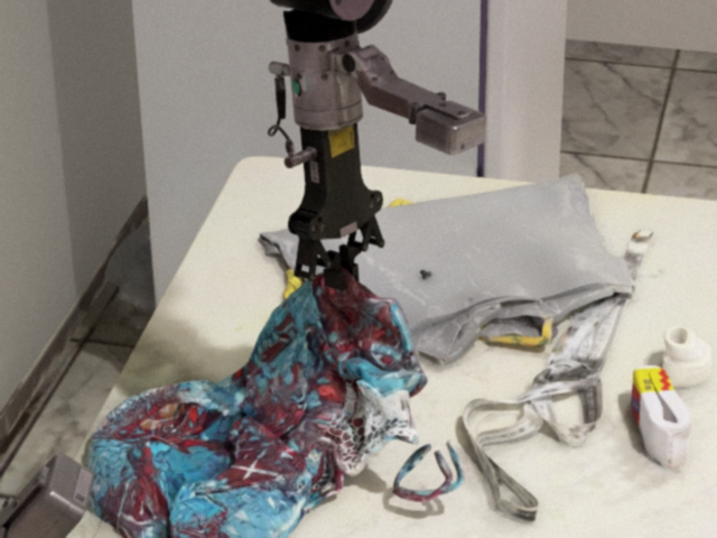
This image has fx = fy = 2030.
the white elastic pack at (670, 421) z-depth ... 175 cm
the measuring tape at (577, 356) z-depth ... 190 cm
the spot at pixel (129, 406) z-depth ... 182 cm
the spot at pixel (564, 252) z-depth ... 201 cm
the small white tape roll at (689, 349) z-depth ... 184 cm
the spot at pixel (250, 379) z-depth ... 180 cm
